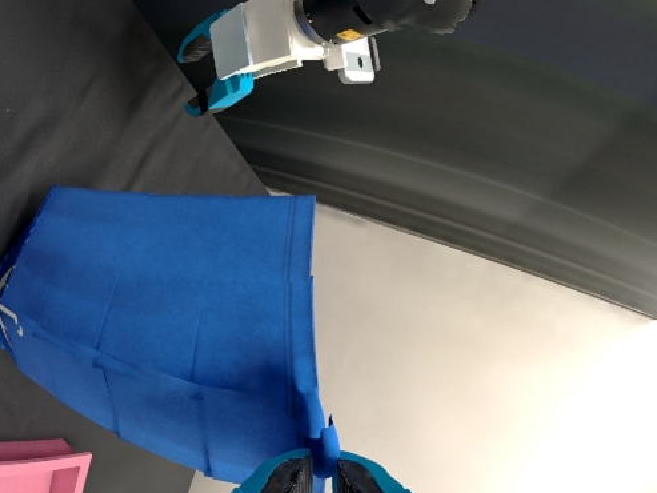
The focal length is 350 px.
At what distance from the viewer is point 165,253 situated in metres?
0.246

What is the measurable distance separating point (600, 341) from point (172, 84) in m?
1.288

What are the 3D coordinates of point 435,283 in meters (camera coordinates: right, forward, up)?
(0.315, 1.006, -0.109)

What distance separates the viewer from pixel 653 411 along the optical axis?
2.404 ft

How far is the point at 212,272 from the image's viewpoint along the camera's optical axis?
0.237 m

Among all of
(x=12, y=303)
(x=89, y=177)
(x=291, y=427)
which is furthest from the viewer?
(x=89, y=177)

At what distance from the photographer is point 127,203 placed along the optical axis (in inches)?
10.67

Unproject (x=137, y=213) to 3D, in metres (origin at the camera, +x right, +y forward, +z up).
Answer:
(-0.159, 0.264, 0.027)

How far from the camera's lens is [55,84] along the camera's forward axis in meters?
0.297

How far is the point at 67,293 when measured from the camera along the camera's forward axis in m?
0.236

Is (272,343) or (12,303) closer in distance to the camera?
(272,343)

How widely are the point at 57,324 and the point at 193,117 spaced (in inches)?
17.40

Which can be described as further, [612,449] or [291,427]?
[612,449]

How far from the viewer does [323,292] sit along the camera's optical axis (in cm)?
106.3

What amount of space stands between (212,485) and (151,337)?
1.088 m

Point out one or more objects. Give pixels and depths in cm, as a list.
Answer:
- folded garment (175, 335): 21.5 cm

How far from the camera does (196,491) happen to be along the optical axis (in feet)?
3.151

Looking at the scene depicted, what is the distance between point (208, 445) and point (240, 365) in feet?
0.217
